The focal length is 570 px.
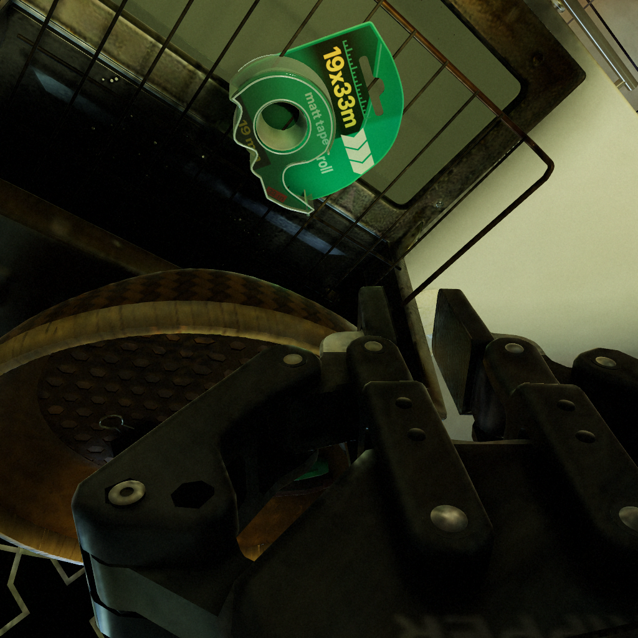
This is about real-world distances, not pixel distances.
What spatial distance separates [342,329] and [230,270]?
283 millimetres

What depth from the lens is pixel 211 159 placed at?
0.430m

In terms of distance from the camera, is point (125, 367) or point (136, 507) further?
point (125, 367)

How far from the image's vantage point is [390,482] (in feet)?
0.268

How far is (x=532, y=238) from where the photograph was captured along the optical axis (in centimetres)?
61.2

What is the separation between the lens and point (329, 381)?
0.123m

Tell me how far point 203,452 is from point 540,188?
552 mm

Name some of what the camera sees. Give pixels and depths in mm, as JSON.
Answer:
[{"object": "wire rack", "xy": [496, 220], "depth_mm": 393}]

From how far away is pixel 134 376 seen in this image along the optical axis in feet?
1.025

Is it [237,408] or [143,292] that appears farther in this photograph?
[143,292]

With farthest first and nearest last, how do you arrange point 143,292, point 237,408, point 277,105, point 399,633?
point 277,105, point 143,292, point 237,408, point 399,633

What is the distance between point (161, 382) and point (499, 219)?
250 millimetres

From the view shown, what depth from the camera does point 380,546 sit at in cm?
7.7

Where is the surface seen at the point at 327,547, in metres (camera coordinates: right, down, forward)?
(0.001, 0.031, 0.077)

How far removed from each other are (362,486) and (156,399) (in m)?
0.262

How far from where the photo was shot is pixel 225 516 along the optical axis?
0.265 feet

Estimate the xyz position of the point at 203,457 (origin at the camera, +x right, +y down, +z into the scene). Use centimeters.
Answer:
(-1.8, 2.2, 9.0)

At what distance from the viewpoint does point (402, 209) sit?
479 millimetres
